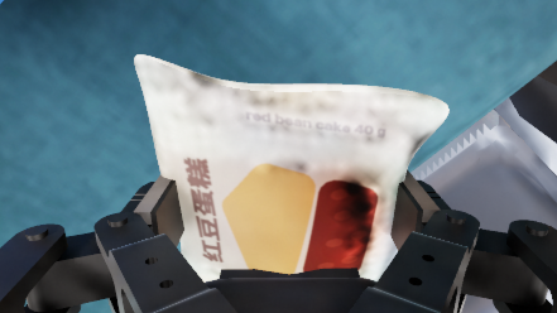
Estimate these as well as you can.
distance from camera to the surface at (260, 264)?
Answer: 149 millimeters.
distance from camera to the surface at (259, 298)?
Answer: 79 millimeters.
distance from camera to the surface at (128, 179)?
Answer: 257 millimeters.
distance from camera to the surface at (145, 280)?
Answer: 76 millimeters.
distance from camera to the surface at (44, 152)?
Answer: 247 millimeters.
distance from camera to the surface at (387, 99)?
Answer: 119 millimeters.
